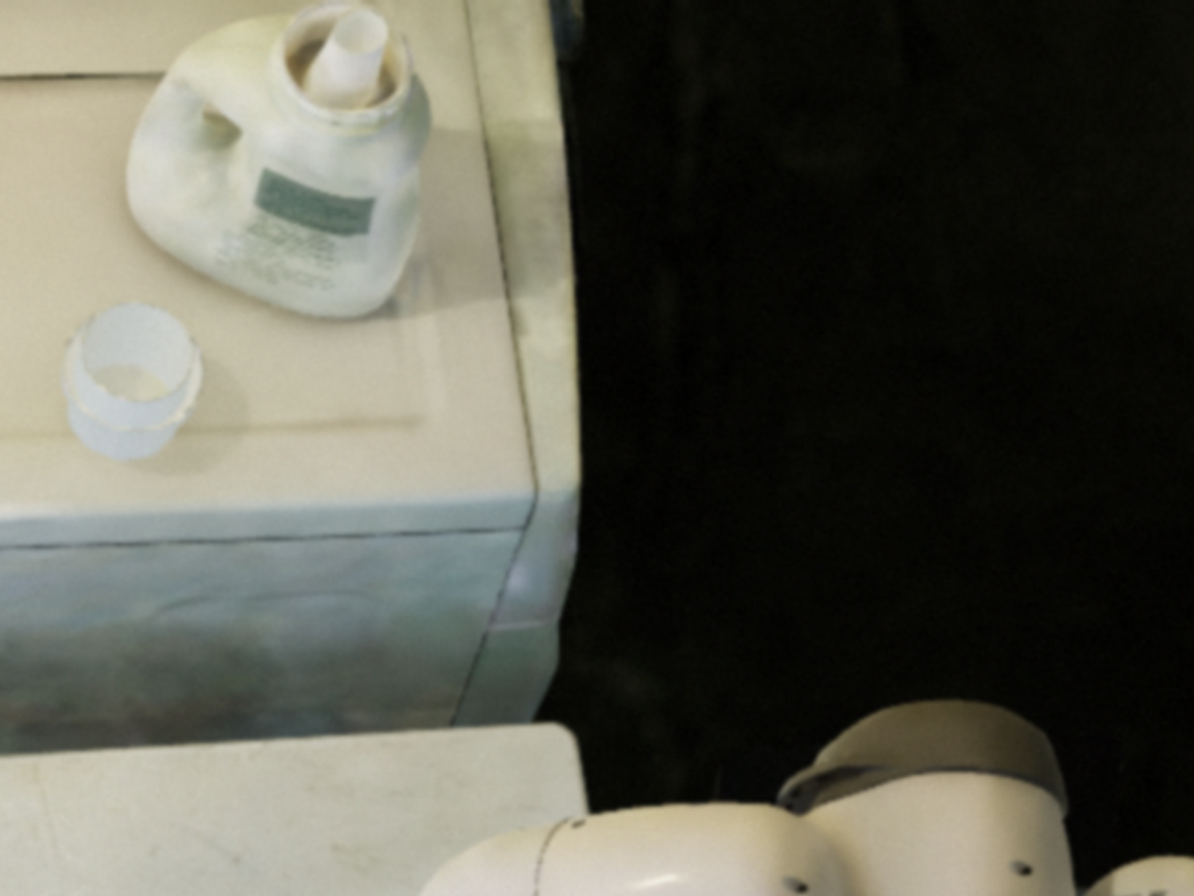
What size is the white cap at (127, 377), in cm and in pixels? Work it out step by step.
Actual span ≈ 8.0 cm
Endpoints: (73, 432), (181, 324)
Span in the image = √((181 - 73)² + (432 - 324)²) = 153 px
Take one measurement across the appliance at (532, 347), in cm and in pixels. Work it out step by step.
Actual span ≈ 27.2 cm
Endpoints: (531, 119), (534, 629)
Span in the image = √((534 - 531)² + (629 - 119)²) = 510 px
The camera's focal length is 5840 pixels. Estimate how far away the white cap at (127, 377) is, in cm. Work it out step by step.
Depth = focal length · actual span / span in the image = 5840 · 8.0 / 153 = 305.4 cm
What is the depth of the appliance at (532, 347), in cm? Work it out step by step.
Depth = focal length · actual span / span in the image = 5840 · 27.2 / 510 = 311.5 cm
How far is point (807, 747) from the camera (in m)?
4.094
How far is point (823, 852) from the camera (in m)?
2.438
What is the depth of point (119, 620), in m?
3.095
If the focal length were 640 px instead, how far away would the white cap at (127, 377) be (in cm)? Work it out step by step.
Depth = focal length · actual span / span in the image = 640 · 8.0 / 153 = 33.5 cm
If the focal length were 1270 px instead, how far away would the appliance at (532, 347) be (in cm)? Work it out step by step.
Depth = focal length · actual span / span in the image = 1270 · 27.2 / 510 = 67.7 cm
